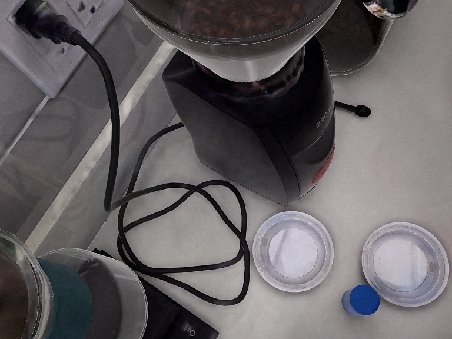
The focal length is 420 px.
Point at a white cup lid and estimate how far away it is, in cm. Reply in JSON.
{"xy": [299, 236], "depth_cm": 50.7}
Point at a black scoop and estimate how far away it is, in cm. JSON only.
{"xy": [363, 111], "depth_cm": 54.9}
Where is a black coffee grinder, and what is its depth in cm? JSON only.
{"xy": [243, 97], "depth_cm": 32.7}
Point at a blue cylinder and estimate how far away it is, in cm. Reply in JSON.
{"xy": [366, 306], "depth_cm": 42.0}
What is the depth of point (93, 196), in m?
0.490
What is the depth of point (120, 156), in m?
0.502
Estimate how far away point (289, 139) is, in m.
0.361
